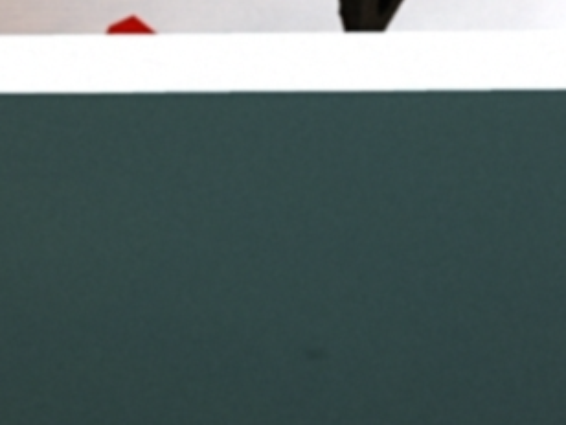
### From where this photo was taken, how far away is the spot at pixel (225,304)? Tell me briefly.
It's roughly 93.8 cm from the lens.

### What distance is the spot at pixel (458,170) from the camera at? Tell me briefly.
The depth is 90.1 cm.

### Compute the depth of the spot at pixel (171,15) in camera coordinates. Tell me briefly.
It's roughly 145.3 cm from the lens.

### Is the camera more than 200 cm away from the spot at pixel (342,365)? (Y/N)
N

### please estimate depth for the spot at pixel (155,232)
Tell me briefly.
Its depth is about 91.9 cm.

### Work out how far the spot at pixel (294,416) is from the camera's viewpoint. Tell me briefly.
Looks like 96.8 cm.

